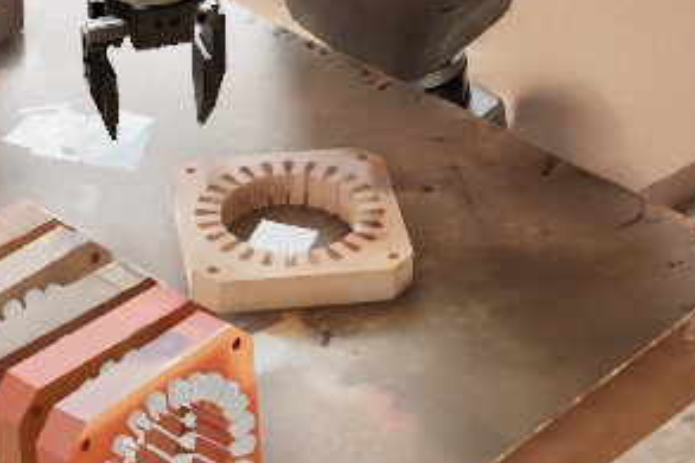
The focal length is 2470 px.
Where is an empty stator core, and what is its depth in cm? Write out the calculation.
Location: (354, 195)
Edges: (180, 238), (402, 221)
Span in the image = sqrt((402 - 180)^2 + (238 - 221)^2) = 223 px
Real span: about 13.1 cm
Depth = focal length * real span / span in the image = 2470 * 13.1 / 223 = 145.1 cm
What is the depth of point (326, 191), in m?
1.488
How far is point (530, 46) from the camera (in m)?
3.148
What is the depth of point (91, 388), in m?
1.163
